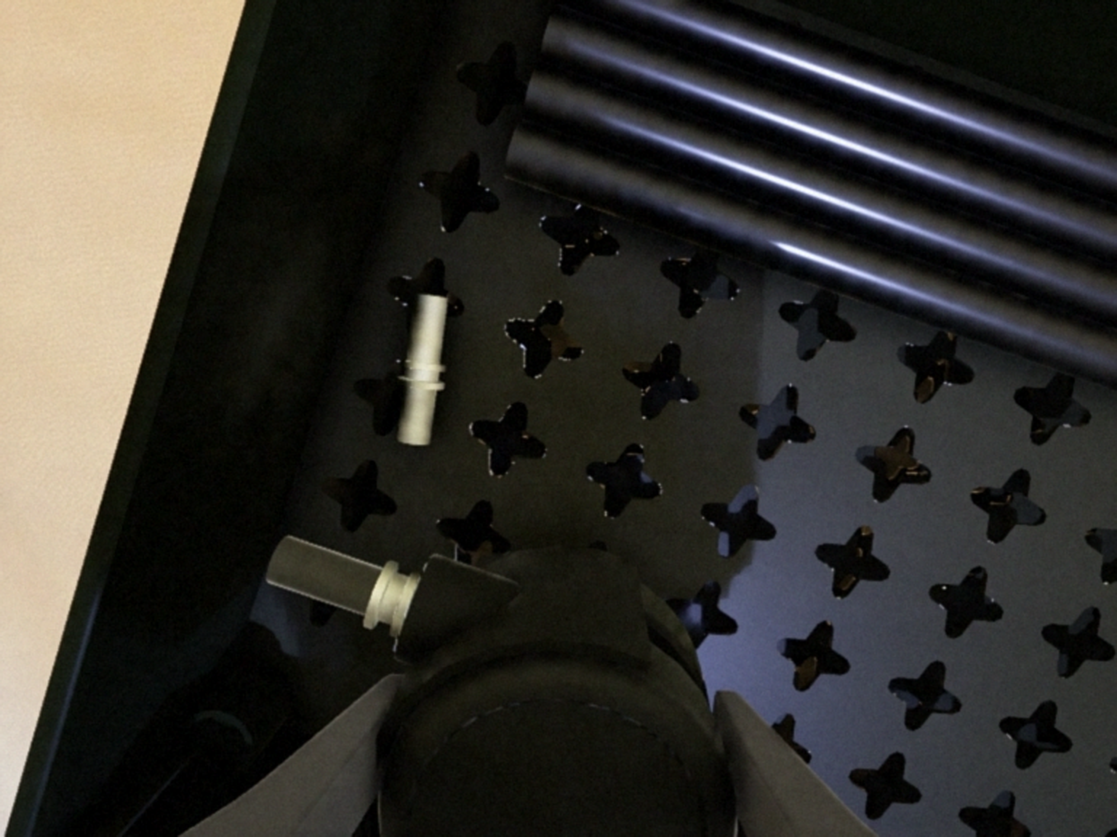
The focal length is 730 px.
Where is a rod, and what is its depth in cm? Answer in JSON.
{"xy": [679, 26], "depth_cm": 13.3}
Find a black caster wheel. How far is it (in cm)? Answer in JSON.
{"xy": [566, 693], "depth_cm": 8.2}
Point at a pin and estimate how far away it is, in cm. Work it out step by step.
Position in the image: (415, 433)
Endpoints: (414, 444), (429, 292)
Size in pixels = √((429 - 414)² + (444 - 292)²) = 153 px
Real size ≈ 3.0 cm
Distance from the camera = focal length × real size / size in pixels = 730 × 3.0 / 153 = 14.3 cm
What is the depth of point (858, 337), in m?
0.15
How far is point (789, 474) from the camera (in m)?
0.15
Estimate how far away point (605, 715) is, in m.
0.08
